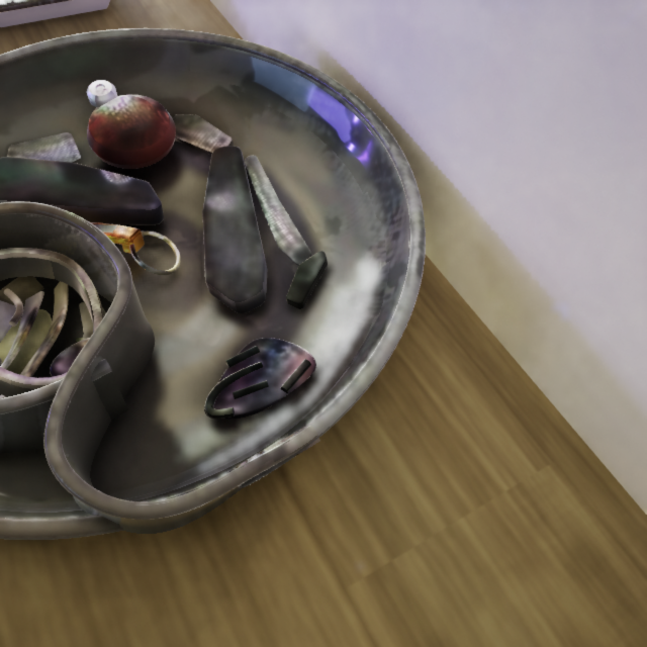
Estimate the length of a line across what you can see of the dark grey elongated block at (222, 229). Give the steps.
True size ≈ 2.7 cm
Endpoints: (203, 230), (258, 228)
Size in the image = √((258 - 203)² + (230 - 228)²) = 55 px
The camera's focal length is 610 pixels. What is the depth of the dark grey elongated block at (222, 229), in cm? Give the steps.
Distance = focal length · true size / size in the image = 610 · 2.7 / 55 = 29.9 cm
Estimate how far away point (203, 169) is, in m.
0.338
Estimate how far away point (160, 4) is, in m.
0.456
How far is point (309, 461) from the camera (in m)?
0.259
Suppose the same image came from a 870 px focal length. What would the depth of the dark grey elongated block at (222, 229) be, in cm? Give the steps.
Distance = focal length · true size / size in the image = 870 · 2.7 / 55 = 42.7 cm
